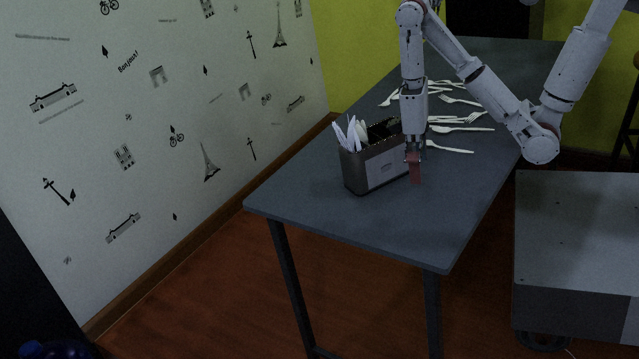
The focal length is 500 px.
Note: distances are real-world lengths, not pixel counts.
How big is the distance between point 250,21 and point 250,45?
115 mm

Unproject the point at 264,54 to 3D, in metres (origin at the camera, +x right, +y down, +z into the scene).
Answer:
(-0.274, -0.627, 2.514)

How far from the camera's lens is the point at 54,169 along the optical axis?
1.753 m

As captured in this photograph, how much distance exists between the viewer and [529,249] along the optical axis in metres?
1.489

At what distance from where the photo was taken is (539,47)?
179.6 cm

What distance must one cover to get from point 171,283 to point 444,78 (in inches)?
56.13

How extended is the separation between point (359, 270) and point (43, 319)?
119.8 cm

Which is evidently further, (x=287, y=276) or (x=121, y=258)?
(x=121, y=258)

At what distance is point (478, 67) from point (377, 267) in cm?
132.0

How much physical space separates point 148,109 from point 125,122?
0.114 meters

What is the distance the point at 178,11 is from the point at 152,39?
17.5 cm

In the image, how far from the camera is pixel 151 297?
2162mm

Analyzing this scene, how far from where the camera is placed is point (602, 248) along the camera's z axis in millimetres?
1443

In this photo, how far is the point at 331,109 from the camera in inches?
121.03

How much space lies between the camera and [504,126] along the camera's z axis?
1.410 m

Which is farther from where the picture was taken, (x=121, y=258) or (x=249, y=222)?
(x=249, y=222)

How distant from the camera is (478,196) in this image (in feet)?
3.870

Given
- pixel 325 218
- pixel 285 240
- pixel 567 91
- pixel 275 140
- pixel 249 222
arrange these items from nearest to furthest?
1. pixel 567 91
2. pixel 325 218
3. pixel 285 240
4. pixel 249 222
5. pixel 275 140

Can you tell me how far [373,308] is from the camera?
6.261 feet

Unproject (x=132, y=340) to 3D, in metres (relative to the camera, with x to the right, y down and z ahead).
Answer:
(-0.730, 0.629, 1.983)

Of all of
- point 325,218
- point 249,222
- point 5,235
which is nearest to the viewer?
point 325,218

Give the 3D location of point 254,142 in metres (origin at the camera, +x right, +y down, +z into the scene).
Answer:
(-0.334, -0.191, 2.582)

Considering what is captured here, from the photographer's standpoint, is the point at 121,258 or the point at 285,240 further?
the point at 121,258
